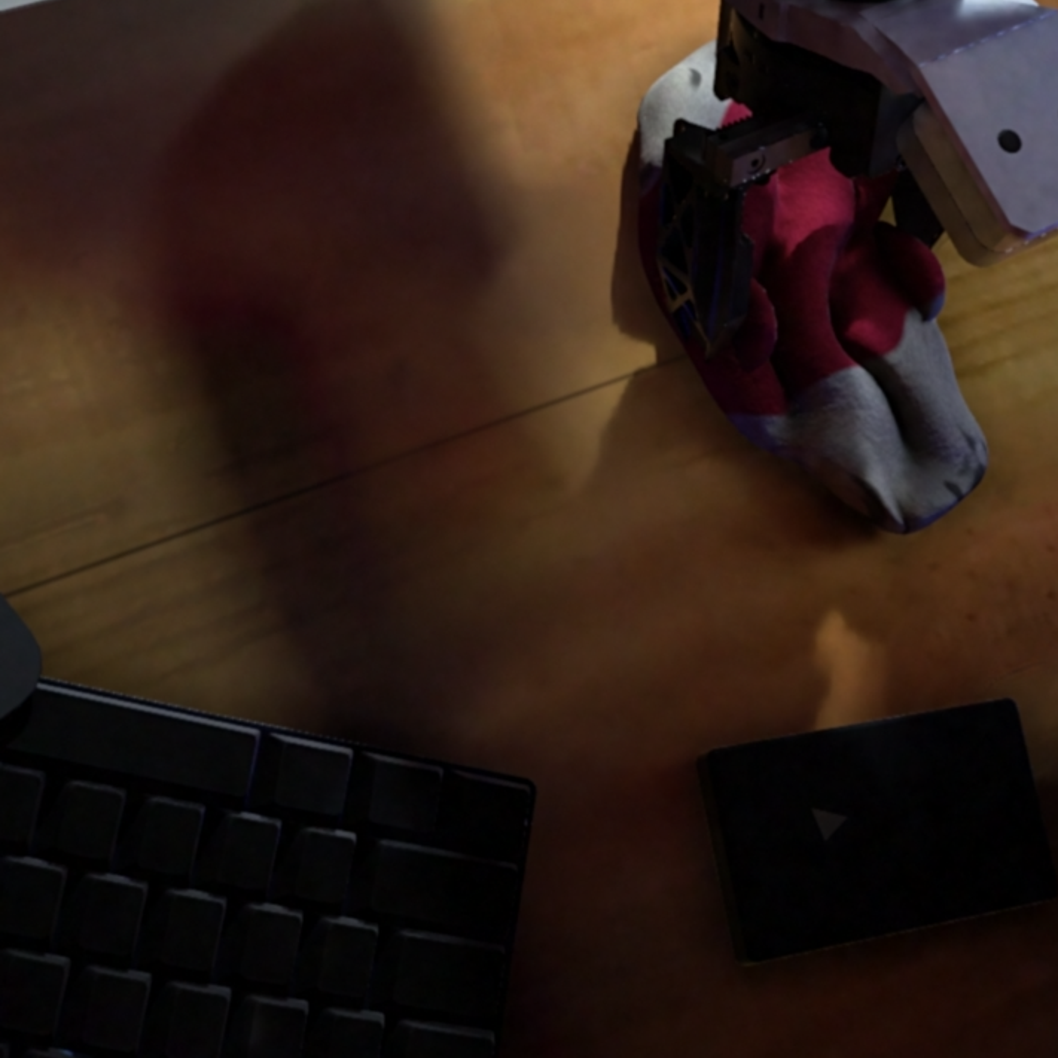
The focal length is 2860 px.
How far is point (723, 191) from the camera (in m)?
0.71
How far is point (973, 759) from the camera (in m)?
0.78
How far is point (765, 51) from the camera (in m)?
0.71
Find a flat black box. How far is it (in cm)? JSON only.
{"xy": [814, 863], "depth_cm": 74.6}
